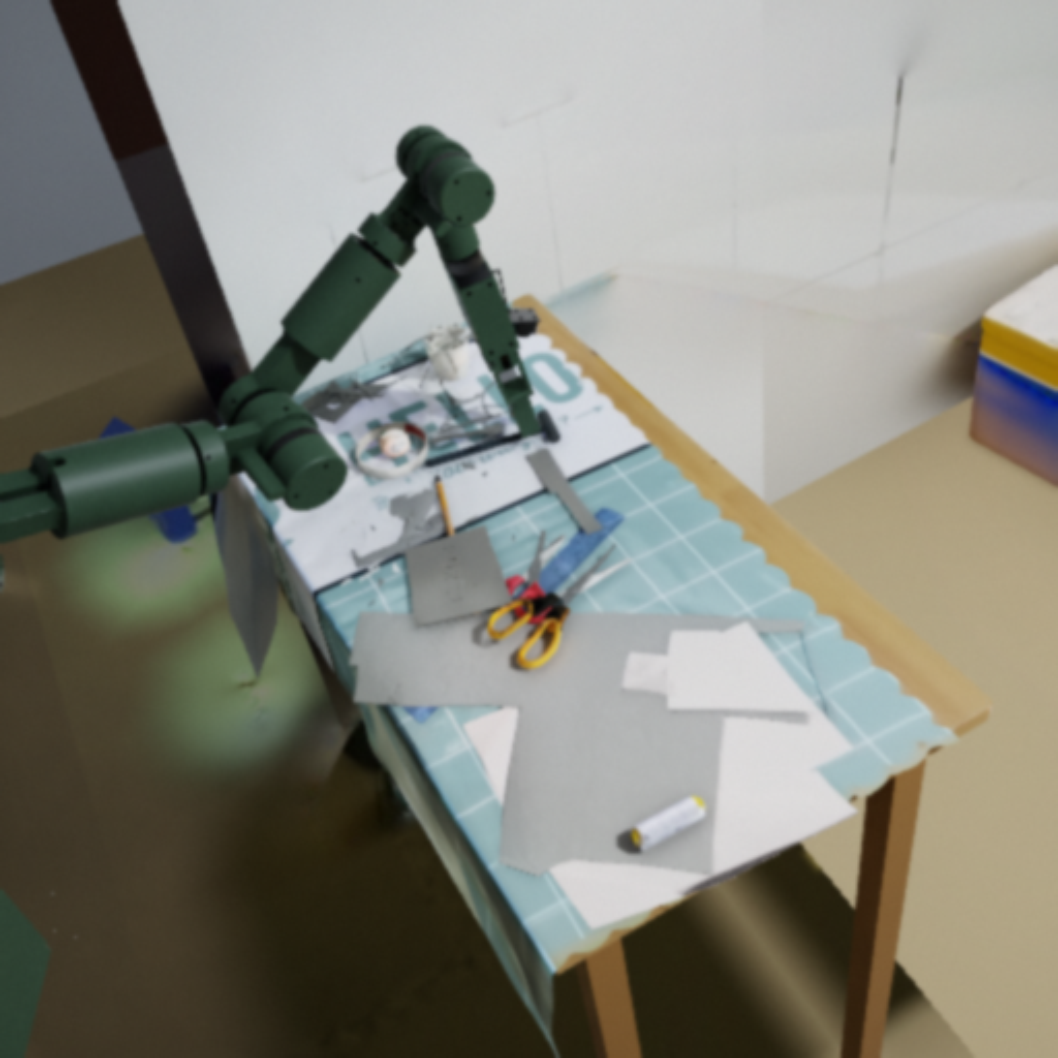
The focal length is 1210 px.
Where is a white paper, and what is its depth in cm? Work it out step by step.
Pixel: (753, 757)
Edge pixels: (725, 761), (828, 718)
Size in the image = √((828 - 725)² + (761 - 718)²) = 112 px
Real size ≈ 10.2 cm
Depth = focal length × real size / size in the image = 1210 × 10.2 / 112 = 110.2 cm
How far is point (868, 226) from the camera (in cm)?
214.9
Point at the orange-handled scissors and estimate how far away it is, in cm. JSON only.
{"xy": [561, 612], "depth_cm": 119.7}
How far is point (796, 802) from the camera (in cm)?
102.5
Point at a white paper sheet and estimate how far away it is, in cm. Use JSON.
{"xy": [728, 676], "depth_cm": 112.8}
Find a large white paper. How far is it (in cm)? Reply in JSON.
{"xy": [751, 842], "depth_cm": 100.4}
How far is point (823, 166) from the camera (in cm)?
201.1
